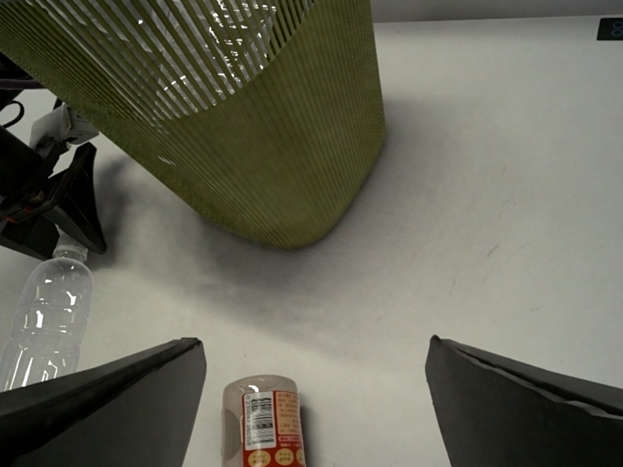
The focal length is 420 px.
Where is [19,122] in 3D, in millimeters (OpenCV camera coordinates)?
(-492, -187, 706)

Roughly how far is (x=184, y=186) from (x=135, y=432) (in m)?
0.308

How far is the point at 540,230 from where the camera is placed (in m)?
0.352

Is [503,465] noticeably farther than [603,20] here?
No

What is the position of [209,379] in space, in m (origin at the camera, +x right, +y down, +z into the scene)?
(-0.091, 0.130, 0.376)

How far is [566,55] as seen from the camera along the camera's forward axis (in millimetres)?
432

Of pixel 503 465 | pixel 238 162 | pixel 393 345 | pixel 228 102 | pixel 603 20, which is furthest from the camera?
pixel 603 20

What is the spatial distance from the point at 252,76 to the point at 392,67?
1.008 ft

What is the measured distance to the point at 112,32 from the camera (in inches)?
7.53

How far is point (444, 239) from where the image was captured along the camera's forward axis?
1.226 feet

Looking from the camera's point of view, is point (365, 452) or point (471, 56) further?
point (471, 56)

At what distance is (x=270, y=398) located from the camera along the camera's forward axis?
296 millimetres

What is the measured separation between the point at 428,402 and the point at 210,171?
0.232 meters

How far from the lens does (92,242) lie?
45.4 cm

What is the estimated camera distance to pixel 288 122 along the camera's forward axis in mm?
286

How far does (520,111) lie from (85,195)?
46.2cm

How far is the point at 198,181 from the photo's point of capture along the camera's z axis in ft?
1.060
